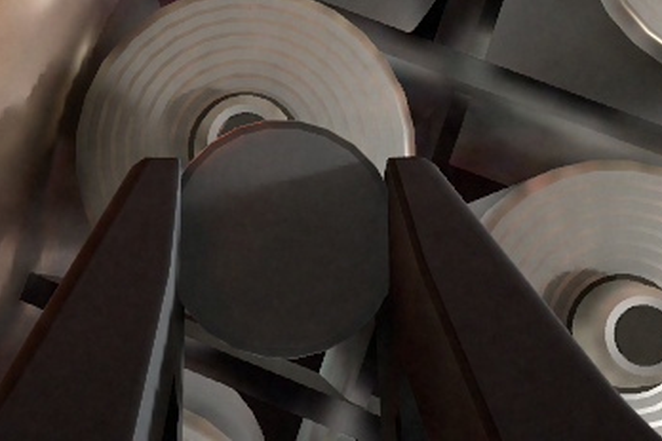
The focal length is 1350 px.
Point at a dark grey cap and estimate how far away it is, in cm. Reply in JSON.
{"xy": [301, 240], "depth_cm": 9.5}
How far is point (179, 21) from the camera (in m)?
0.136
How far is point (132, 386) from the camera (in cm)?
6.6
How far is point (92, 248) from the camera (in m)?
0.081
